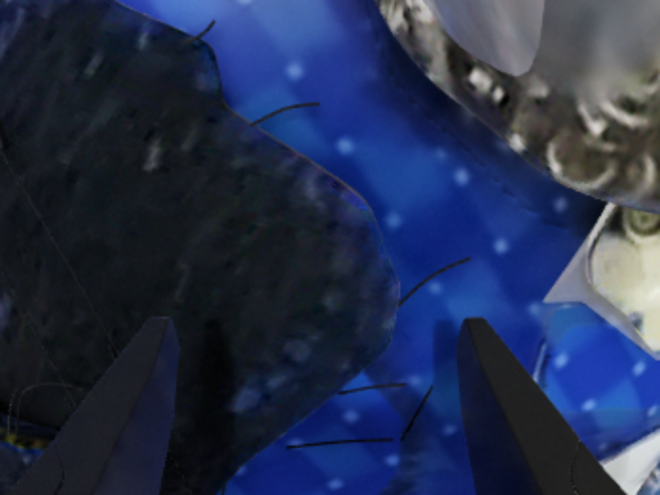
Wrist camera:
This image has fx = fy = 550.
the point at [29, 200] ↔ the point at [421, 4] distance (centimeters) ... 10.9
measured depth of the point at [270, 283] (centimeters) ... 14.2
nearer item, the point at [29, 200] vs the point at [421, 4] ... point at [421, 4]
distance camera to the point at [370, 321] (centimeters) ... 15.2
